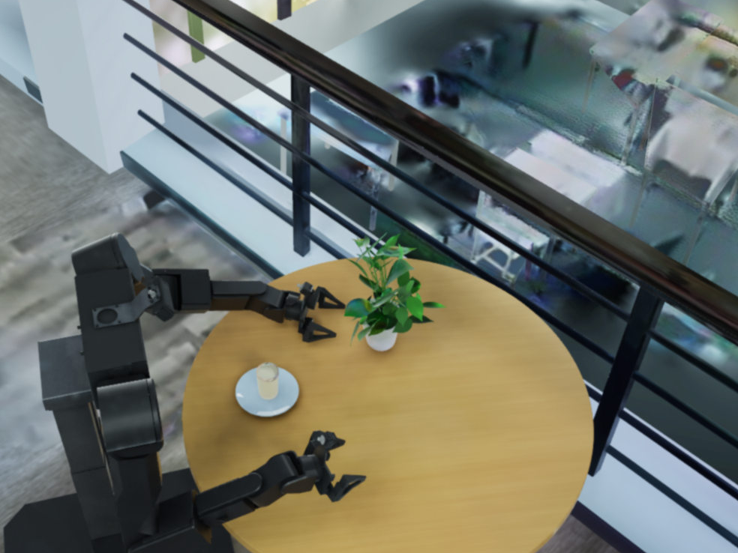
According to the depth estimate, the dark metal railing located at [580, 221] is 2.57 metres from the camera.
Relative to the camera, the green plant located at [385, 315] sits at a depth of 2.45 metres.
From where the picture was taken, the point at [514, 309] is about 2.65 metres away.
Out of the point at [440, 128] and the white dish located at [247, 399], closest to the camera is the white dish located at [247, 399].
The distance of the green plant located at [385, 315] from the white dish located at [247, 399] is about 0.41 metres.
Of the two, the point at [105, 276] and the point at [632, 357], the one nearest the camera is the point at [105, 276].
